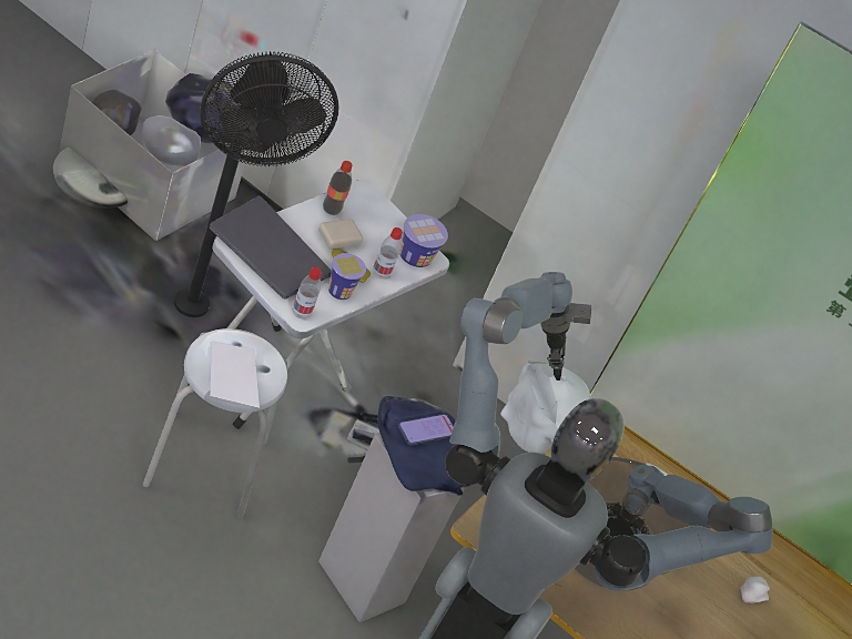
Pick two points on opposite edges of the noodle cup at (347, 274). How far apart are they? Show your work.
Real size ~ 13.1 cm
Edges: (344, 299), (350, 254)
Size in pixels = sqrt((350 - 344)**2 + (299 - 254)**2) = 45 px
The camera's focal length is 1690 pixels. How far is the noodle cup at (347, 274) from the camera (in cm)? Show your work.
Depth = focal length * real size / size in pixels = 1690 * 13.1 / 45 = 492.0 cm
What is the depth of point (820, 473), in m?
4.552
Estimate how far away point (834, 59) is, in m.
3.907
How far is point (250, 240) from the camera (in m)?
4.888
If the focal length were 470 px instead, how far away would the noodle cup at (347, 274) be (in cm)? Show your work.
Depth = focal length * real size / size in pixels = 470 * 13.1 / 45 = 136.8 cm
